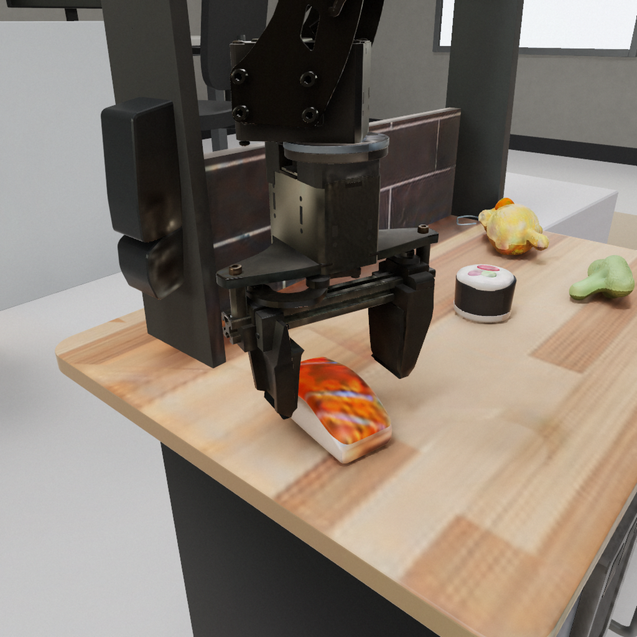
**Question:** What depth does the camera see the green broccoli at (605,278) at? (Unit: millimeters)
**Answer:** 385 mm

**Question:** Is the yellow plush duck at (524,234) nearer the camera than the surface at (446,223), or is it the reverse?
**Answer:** the yellow plush duck at (524,234)

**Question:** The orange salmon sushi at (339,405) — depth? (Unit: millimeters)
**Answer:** 253 mm

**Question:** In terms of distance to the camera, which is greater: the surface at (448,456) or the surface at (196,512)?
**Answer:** the surface at (196,512)

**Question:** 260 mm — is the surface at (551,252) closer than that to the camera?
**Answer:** no

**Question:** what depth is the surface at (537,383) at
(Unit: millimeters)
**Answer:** 305 mm

